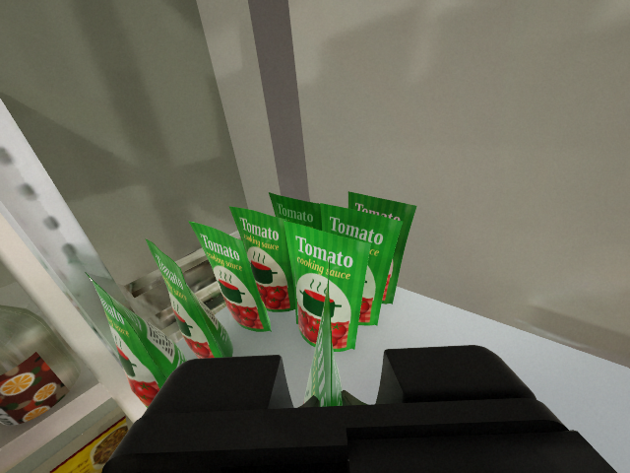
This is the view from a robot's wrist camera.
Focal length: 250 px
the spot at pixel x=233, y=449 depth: 3.0 cm.
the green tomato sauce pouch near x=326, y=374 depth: 10.7 cm.
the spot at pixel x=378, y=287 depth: 31.3 cm.
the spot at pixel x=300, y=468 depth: 3.4 cm.
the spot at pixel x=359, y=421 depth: 3.2 cm.
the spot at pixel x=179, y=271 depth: 23.0 cm.
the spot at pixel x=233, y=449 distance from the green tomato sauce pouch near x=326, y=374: 8.5 cm.
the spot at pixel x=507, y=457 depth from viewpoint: 2.9 cm.
